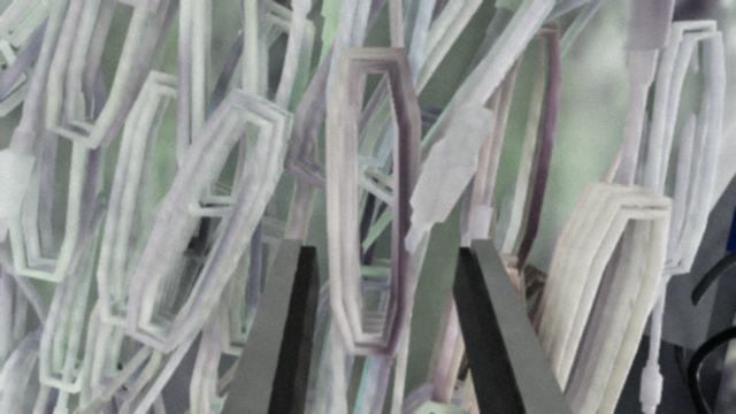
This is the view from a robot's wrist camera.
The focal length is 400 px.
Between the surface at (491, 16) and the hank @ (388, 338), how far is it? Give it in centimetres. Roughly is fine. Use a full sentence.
The direct distance between the hank @ (388, 338) and the surface at (491, 16) works out to 9cm.
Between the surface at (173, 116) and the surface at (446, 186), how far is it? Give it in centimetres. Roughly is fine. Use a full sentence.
The direct distance between the surface at (446, 186) and the surface at (173, 116) works out to 10cm.
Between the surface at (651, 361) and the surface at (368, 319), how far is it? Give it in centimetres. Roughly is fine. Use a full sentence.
The direct distance between the surface at (368, 319) and the surface at (651, 361) works out to 13cm.
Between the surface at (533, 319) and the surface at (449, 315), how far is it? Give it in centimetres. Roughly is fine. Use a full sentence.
The direct distance between the surface at (449, 315) and the surface at (533, 319) works out to 4cm.
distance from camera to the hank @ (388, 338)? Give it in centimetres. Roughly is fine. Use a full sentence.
From where the picture was taken, the hank @ (388, 338) is about 10cm away.
